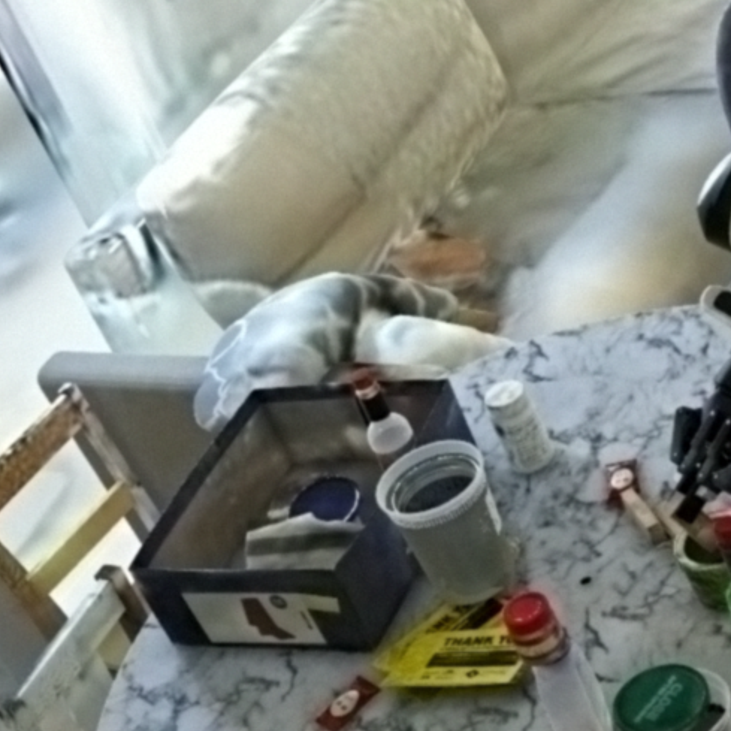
How much further away from here is pixel (118, 452) than the green lid at (668, 686), in m?
1.48

So how far away from us is the translucent plastic tub at (459, 529) in this picture, in m?
2.23

Between pixel (248, 700) and pixel (87, 671), what's closest to the camera?
pixel (248, 700)

how far is it pixel (187, 598) to pixel (561, 550)
(Unit: m)
0.40

Tell me the distance from the camera to pixel (682, 501). (Unit: m)
2.11

What is the distance between the camera and pixel (187, 598), in m?
2.38

What is the distance between the green lid at (668, 686) and the translucent plastic tub at (459, 529), measured point to point, in m?
0.38

What's the depth of pixel (434, 408) in this frame, in m?
2.42

